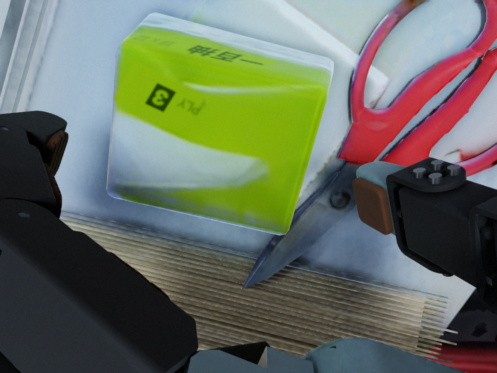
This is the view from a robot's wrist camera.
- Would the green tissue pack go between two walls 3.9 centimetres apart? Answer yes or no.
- No
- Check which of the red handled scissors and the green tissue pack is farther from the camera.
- The red handled scissors
